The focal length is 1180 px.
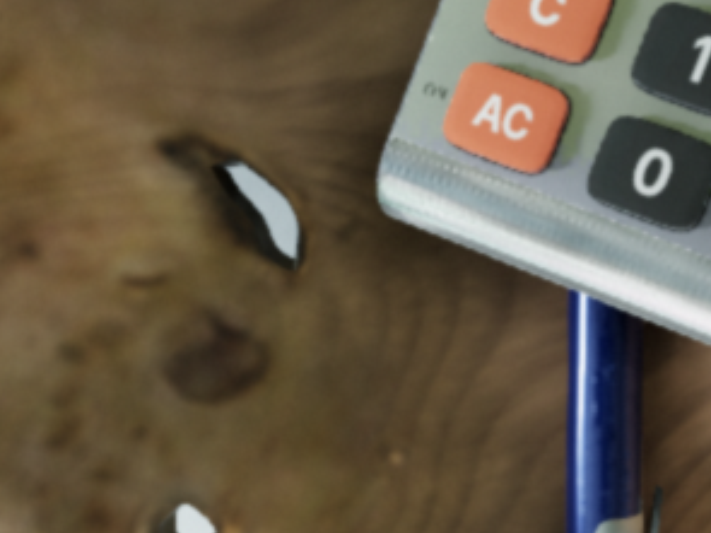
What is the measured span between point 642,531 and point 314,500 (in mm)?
47

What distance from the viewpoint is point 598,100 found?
140 mm

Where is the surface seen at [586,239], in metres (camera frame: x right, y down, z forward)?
(0.028, -0.003, 0.140)

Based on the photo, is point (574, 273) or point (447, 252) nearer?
point (574, 273)

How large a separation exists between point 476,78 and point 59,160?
6.1 cm

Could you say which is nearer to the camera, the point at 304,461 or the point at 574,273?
the point at 574,273

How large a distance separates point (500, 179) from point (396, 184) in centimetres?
1.4

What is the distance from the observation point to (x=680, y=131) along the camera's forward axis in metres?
0.137

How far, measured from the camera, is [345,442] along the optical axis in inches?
6.54

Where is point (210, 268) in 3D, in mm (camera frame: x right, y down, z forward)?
(-20, 0, 164)

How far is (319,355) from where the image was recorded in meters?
0.166

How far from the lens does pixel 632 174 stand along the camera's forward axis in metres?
0.137

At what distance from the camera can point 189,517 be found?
0.223 meters

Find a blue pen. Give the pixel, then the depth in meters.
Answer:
(598, 418), 0.162 meters

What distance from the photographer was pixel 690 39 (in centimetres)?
13.5

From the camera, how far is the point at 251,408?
165 millimetres

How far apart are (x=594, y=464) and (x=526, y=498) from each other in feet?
0.041
